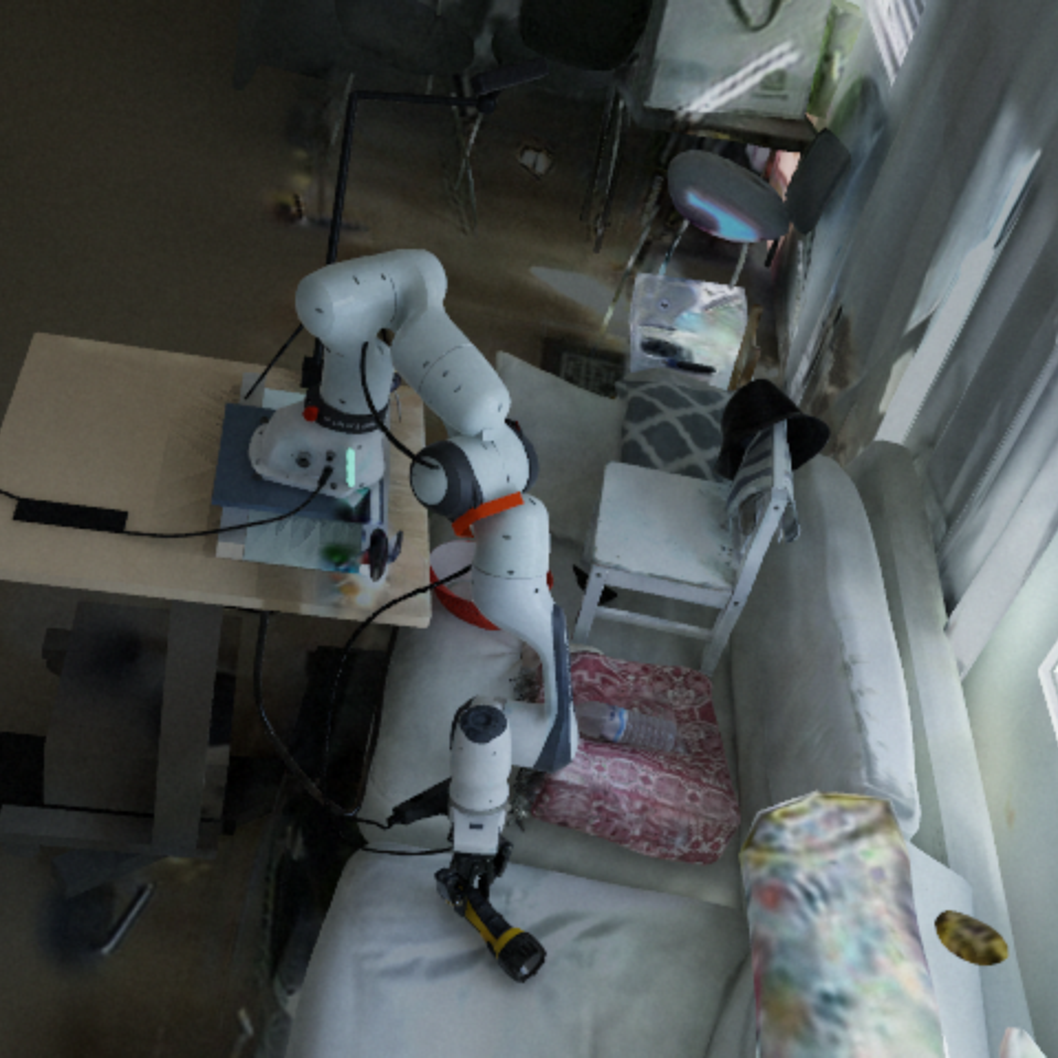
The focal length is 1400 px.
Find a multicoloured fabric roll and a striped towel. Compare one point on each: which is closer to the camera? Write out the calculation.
Multicoloured fabric roll: at (816, 913), depth ≈ 181.5 cm
Striped towel: at (746, 486), depth ≈ 244.3 cm
Comparison: 181.5 < 244.3
Closer to the camera: multicoloured fabric roll
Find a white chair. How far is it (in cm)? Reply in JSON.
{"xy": [675, 519], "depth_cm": 263.1}
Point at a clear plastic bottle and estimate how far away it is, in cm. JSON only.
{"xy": [649, 732], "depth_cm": 241.1}
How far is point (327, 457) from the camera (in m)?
2.247
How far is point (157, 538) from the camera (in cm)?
217.4
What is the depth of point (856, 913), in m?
1.807
